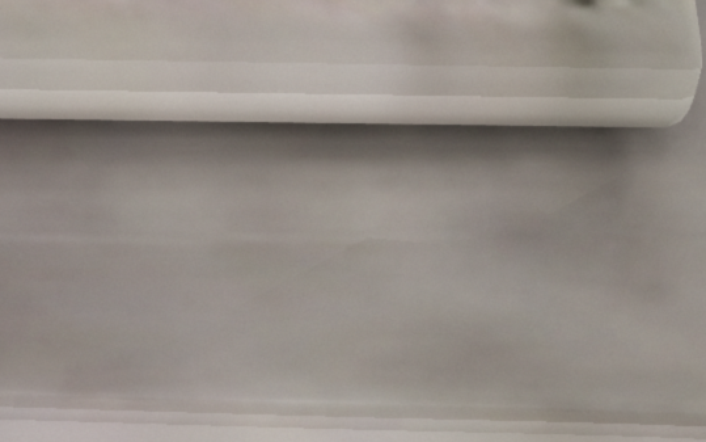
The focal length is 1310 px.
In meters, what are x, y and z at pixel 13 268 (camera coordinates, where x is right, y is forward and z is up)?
(-0.058, 0.221, -0.008)

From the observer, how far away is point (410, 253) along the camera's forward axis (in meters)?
0.23

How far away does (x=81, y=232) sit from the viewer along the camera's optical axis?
0.23 meters

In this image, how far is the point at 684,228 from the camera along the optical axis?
0.24m

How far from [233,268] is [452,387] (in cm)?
4.3

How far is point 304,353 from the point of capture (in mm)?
212

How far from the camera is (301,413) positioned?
20.5 centimetres

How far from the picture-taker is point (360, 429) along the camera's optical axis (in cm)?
20.6

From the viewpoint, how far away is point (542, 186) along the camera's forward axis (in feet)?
0.79

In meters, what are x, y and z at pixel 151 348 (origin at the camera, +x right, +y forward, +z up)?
(-0.033, 0.211, -0.021)

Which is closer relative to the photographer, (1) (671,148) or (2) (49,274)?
(2) (49,274)

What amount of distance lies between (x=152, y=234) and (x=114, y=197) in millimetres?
12

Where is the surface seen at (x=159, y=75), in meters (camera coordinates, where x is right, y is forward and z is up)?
(-0.034, 0.226, 0.025)

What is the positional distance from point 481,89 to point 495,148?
0.72 inches

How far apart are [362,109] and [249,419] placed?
0.201 feet

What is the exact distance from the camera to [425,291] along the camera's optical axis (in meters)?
0.22

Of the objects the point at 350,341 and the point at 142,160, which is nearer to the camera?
the point at 350,341

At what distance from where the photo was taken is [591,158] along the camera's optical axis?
0.25 metres

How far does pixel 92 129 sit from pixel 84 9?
0.093ft
